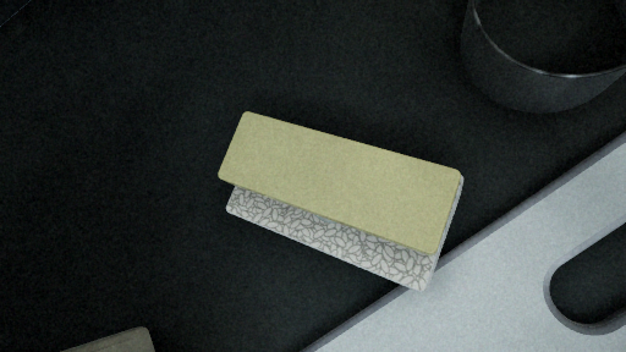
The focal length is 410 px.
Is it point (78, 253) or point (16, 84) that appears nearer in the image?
point (78, 253)

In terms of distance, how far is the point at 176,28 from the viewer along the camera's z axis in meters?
0.189

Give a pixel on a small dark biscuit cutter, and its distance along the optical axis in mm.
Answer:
(478, 55), 134 mm

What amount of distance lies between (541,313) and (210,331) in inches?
4.64

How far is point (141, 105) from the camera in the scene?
0.186 m

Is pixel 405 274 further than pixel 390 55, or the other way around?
pixel 390 55

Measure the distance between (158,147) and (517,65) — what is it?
5.66 inches

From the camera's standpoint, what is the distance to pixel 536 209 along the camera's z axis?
0.435 ft

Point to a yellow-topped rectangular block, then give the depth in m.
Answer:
(276, 169), 0.127 m

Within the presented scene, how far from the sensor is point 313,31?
172 mm

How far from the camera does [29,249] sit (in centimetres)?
18.7

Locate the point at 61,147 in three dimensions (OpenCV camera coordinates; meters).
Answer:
(-0.119, -0.014, 0.193)

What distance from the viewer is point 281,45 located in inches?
6.85

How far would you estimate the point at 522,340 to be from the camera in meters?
0.127

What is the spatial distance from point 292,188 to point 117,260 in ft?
0.325

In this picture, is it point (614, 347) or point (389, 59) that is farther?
point (389, 59)

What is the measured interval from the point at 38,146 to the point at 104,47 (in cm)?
5.8

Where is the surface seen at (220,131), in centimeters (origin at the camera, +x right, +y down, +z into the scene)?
(-4.0, -1.9, 17.4)

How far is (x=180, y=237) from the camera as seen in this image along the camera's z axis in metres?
0.170
